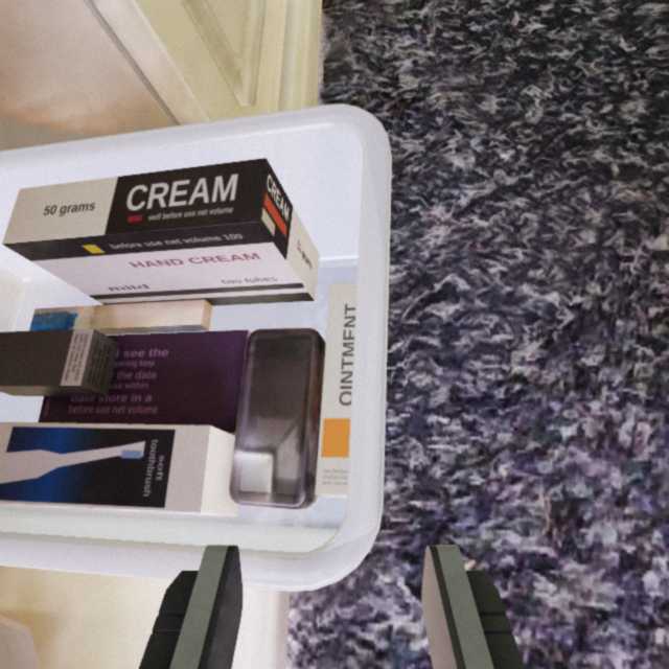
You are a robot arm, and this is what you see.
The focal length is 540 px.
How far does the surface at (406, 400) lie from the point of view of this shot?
approx. 39.4 centimetres
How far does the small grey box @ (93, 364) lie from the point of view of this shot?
approx. 33.1 centimetres
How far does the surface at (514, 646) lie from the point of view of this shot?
approx. 10.5 centimetres
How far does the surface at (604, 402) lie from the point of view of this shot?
approx. 36.0 centimetres
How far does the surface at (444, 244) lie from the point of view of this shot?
approx. 43.0 centimetres
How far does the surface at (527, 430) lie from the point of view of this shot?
approx. 36.7 centimetres
